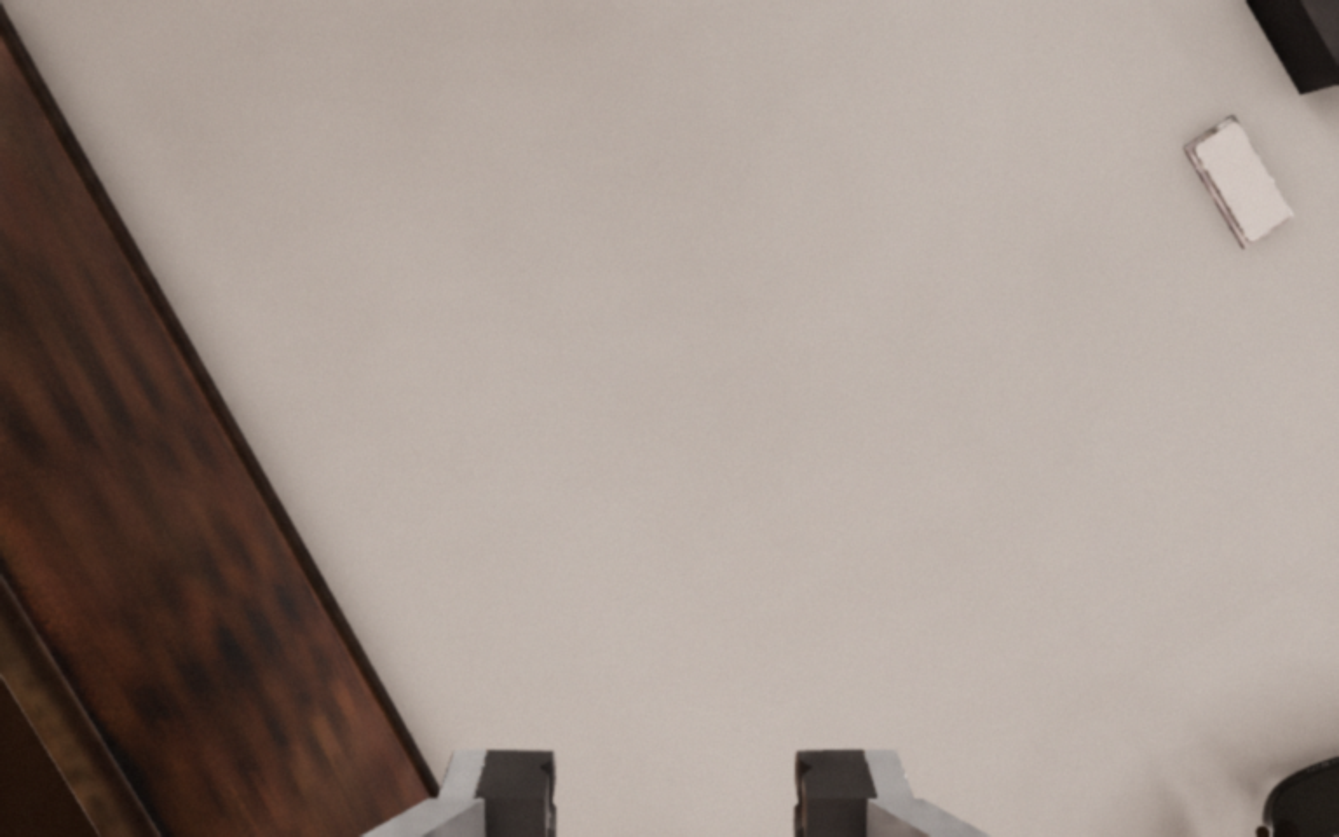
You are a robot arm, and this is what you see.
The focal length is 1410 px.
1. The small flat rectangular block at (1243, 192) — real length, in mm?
31 millimetres.
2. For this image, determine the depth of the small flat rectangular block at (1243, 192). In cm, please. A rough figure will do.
37 centimetres.
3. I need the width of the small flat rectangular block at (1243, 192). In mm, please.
16 millimetres.
